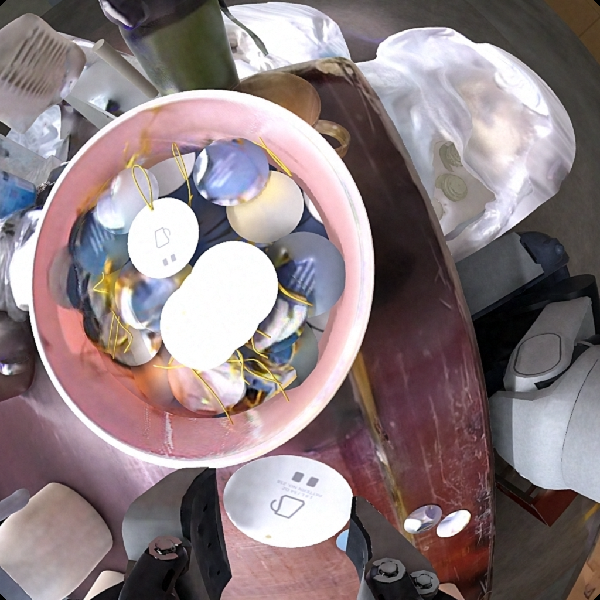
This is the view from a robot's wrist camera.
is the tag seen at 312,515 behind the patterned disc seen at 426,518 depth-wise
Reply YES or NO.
NO.
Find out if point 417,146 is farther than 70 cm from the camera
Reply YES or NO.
NO.
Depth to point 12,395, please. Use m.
0.234 m.
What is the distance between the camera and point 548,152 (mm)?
Depth: 344 mm.
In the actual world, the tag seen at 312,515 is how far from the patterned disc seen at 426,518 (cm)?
Just about 30.0 cm.
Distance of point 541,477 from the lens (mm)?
Its depth is about 261 mm.
